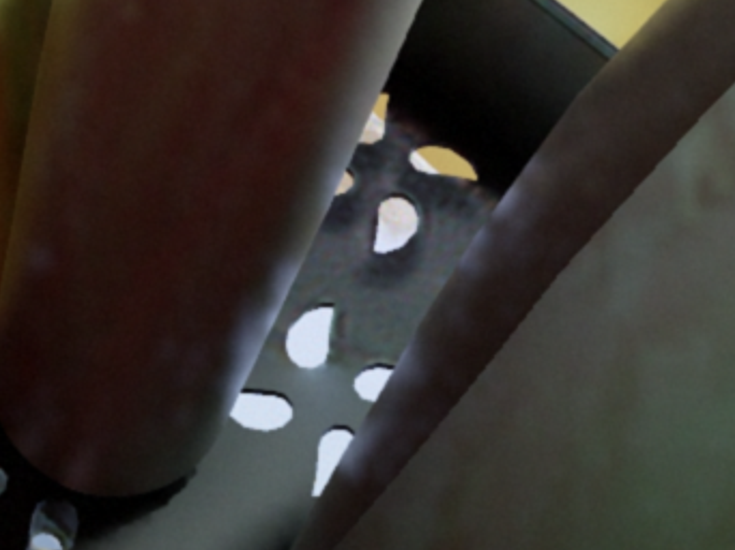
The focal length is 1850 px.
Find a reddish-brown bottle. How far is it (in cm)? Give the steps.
Location: (151, 194)
Edges: (47, 27), (380, 95)
Size in pixels = √((380 - 47)² + (95 - 27)²) = 340 px
Physical size ≈ 2.5 cm
Distance = focal length × physical size / size in pixels = 1850 × 2.5 / 340 = 13.6 cm
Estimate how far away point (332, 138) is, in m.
0.127
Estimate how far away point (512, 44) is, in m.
0.200
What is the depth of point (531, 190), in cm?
11.4
